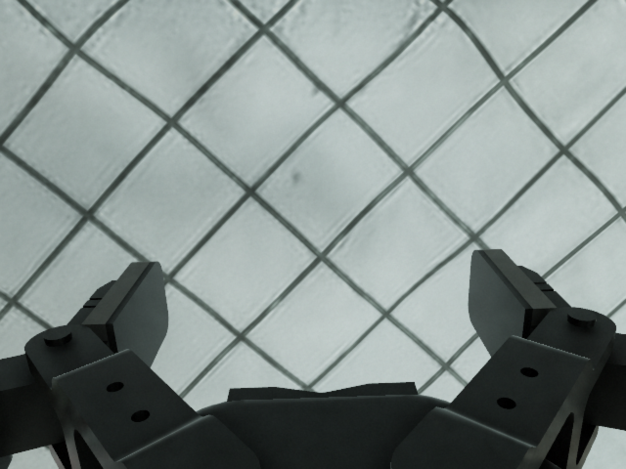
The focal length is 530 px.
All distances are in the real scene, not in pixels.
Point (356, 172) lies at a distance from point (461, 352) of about 9.4 centimeters.
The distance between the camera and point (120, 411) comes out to 7.3 centimeters.
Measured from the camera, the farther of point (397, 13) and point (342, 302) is point (342, 302).
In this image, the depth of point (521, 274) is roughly 12.5 centimeters.
